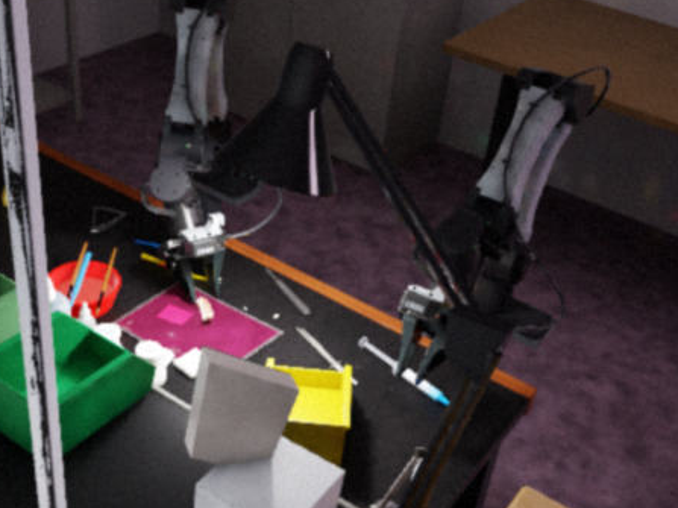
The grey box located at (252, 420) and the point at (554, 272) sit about 2.388 meters from each other.
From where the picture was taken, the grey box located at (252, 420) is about 0.873 meters away.
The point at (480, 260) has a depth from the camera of 1.321 meters.
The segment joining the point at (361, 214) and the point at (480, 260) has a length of 1.982 meters.
